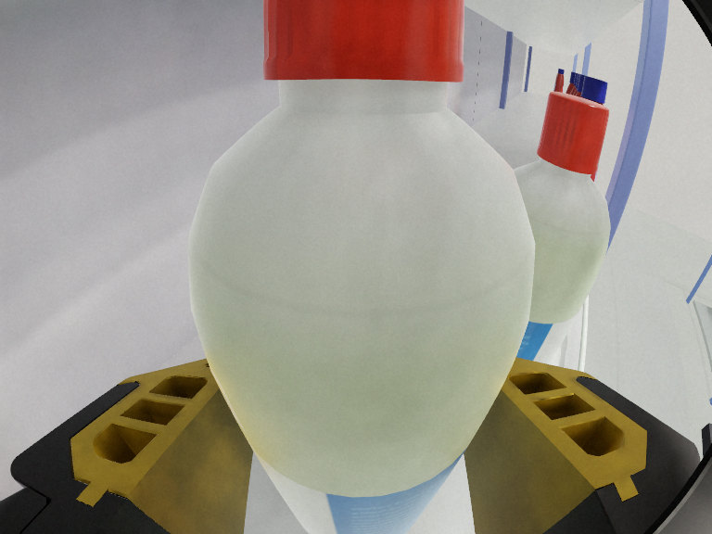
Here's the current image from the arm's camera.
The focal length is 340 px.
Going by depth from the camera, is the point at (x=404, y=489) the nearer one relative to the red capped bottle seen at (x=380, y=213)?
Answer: no
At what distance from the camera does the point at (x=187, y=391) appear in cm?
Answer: 7.2 cm
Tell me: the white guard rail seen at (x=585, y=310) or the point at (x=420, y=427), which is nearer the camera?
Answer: the point at (x=420, y=427)
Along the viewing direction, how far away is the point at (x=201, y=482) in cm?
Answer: 5.2 cm
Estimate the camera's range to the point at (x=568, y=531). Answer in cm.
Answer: 3.3 cm
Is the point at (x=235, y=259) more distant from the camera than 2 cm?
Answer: yes
